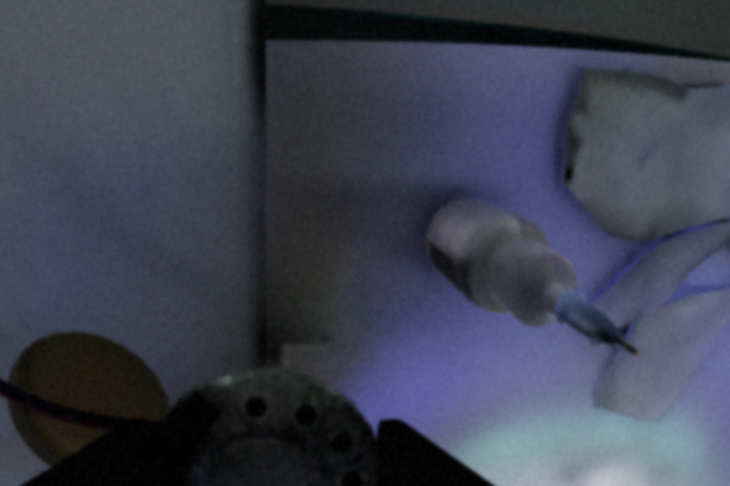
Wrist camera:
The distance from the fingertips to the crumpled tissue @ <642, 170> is 0.184 metres.
